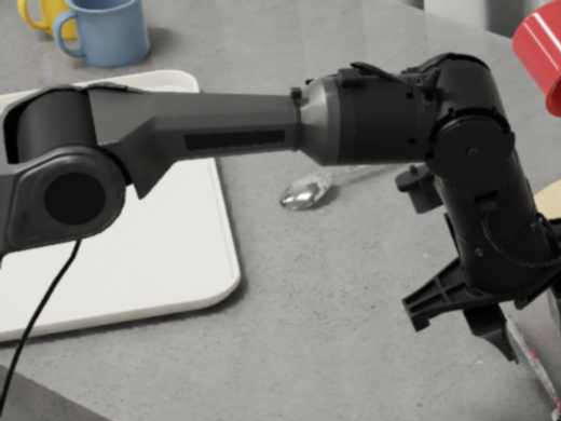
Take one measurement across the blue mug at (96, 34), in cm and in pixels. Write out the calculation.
Physical span ~ 8.9 cm
Opposite edges: (53, 34), (147, 34)
Span in the image = 147 - 53 = 94 px
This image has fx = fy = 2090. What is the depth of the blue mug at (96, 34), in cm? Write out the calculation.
Depth = focal length * physical span / span in the image = 2090 * 8.9 / 94 = 197.9 cm
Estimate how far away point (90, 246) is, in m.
1.714
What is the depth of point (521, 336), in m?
1.568
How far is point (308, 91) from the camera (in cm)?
131.4
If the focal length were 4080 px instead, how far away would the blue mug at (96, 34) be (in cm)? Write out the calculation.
Depth = focal length * physical span / span in the image = 4080 * 8.9 / 94 = 386.3 cm
